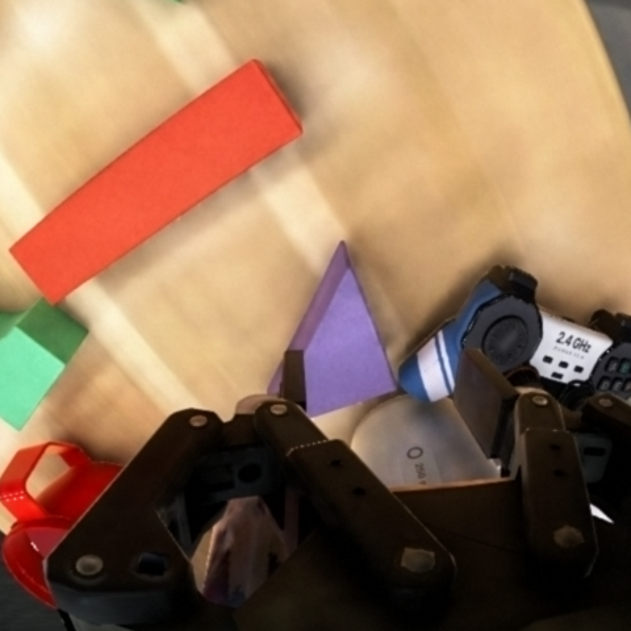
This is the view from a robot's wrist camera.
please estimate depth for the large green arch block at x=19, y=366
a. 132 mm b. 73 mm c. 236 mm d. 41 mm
c. 236 mm
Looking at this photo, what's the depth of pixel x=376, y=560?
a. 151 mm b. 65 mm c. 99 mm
b. 65 mm
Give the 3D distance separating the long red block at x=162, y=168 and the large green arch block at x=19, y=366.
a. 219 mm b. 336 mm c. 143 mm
c. 143 mm
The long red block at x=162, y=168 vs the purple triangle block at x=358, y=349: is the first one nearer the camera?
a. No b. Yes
b. Yes
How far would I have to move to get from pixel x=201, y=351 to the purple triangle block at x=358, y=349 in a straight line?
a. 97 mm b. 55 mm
a. 97 mm
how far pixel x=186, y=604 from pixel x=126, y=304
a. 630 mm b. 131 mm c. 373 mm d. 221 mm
d. 221 mm
